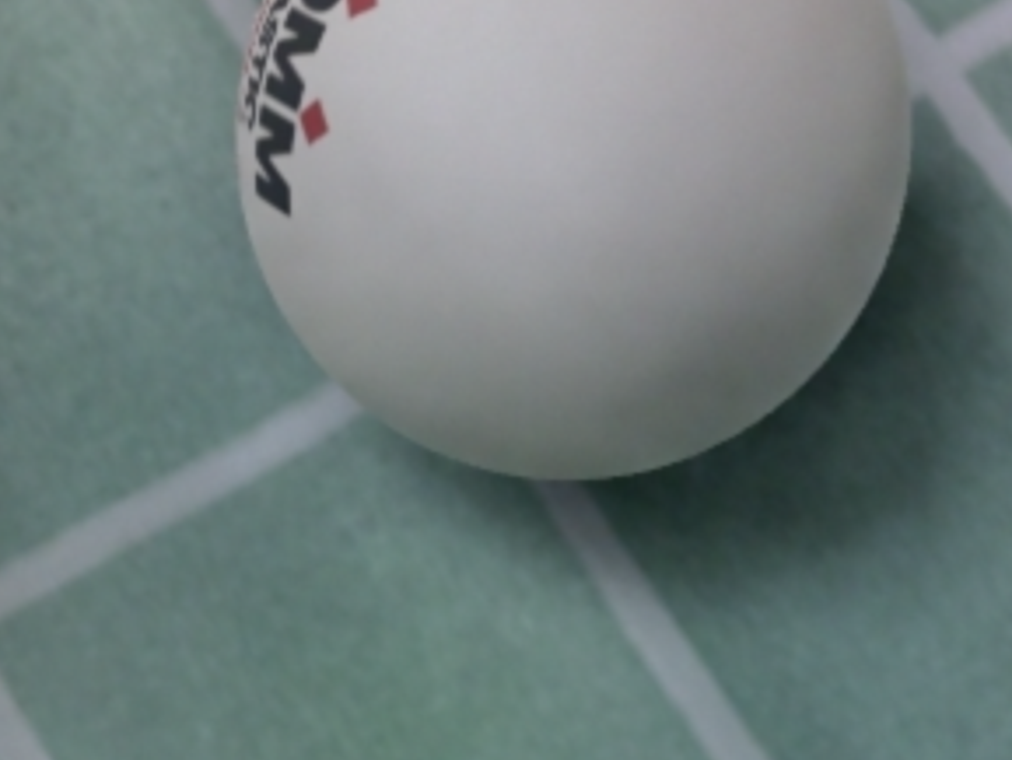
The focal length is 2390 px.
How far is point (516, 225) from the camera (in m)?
0.13
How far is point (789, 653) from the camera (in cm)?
15.5
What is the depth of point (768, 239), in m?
0.13
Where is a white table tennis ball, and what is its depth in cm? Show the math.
Position in the image: (488, 127)
Edge pixels: (238, 189), (906, 189)
Size in pixels = 906 - 238 = 668 px
Physical size ≈ 3.8 cm
Distance from the camera = focal length · physical size / size in pixels = 2390 · 3.8 / 668 = 13.6 cm
